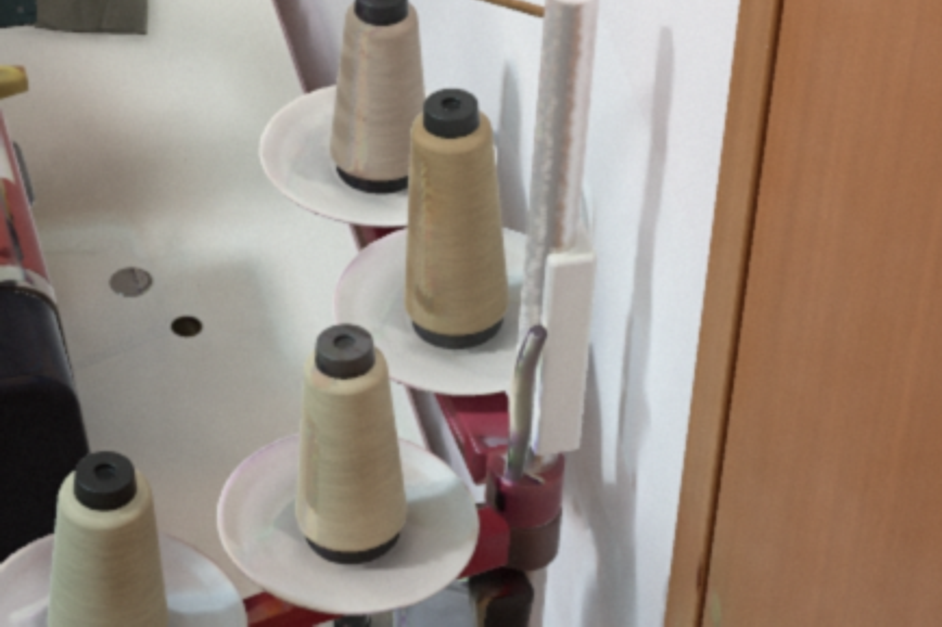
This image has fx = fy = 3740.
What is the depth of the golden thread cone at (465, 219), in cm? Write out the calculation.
True size ≈ 4.7 cm
Opposite edges: (408, 219), (501, 219)
Apparent size = 501 − 408 = 93 px
Depth = focal length × true size ÷ apparent size = 3740 × 4.7 ÷ 93 = 189.0 cm
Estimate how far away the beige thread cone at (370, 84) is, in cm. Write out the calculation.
True size ≈ 4.7 cm
Opposite edges: (336, 81), (424, 91)
Apparent size = √((424 − 336)² + (91 − 81)²) = 89 px
Depth = focal length × true size ÷ apparent size = 3740 × 4.7 ÷ 89 = 197.5 cm
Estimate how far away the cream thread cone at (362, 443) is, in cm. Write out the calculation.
True size ≈ 4.8 cm
Opposite edges: (299, 443), (398, 443)
Apparent size = 398 − 299 = 99 px
Depth = focal length × true size ÷ apparent size = 3740 × 4.8 ÷ 99 = 181.3 cm
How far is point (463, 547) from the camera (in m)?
1.828
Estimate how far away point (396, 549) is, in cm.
183.3
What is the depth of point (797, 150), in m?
1.500
